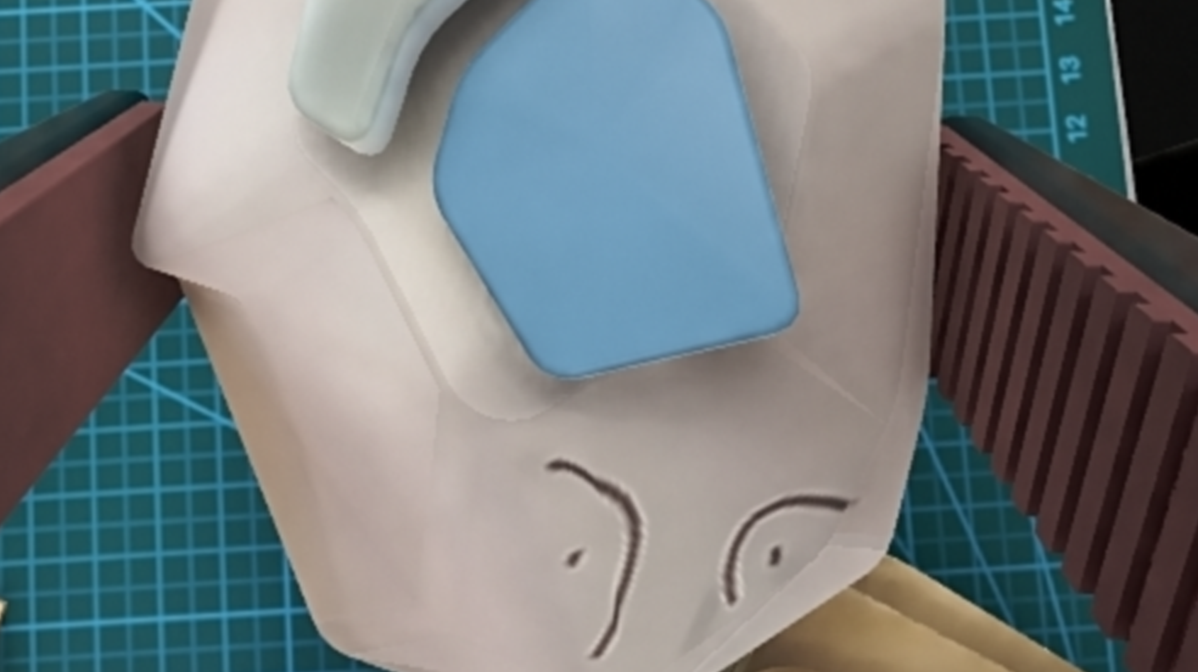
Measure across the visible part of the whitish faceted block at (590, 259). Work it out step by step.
Actual size ≈ 6.6 cm
Edge pixels: (136, 220), (932, 289)
Size in the image = √((932 − 136)² + (289 − 220)²) = 799 px
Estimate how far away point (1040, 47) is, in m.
0.177
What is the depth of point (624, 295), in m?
0.067
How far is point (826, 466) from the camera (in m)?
0.086
